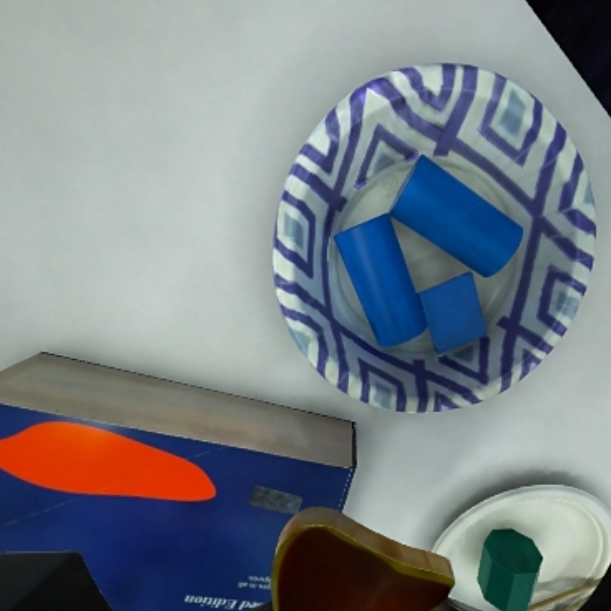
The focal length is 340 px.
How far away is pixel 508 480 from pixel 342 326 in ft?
0.561

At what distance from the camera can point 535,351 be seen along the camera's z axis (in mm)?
147

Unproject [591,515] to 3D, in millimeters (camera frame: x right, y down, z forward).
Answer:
(211, 155, 182)

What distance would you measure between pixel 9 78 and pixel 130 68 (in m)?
0.051

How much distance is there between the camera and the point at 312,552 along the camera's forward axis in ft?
0.347

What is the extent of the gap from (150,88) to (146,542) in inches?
8.84

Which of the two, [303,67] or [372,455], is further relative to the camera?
[372,455]

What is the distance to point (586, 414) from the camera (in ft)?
0.604

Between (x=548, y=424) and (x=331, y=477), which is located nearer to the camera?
(x=331, y=477)

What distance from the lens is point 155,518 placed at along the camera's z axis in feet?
0.602

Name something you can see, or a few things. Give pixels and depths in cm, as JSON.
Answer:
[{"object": "green block", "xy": [502, 560], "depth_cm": 17.9}, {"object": "smaller blue block", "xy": [455, 303], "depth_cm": 16.5}, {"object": "blue cylinder block", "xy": [445, 213], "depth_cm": 15.1}]

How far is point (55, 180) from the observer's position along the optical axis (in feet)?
0.675

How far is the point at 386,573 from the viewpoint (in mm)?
101

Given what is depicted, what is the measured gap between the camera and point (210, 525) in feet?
0.595

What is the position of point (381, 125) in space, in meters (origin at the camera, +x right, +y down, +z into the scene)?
(0.036, -0.068, 0.150)

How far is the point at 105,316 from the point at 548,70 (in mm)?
258

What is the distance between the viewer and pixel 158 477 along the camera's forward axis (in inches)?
7.01
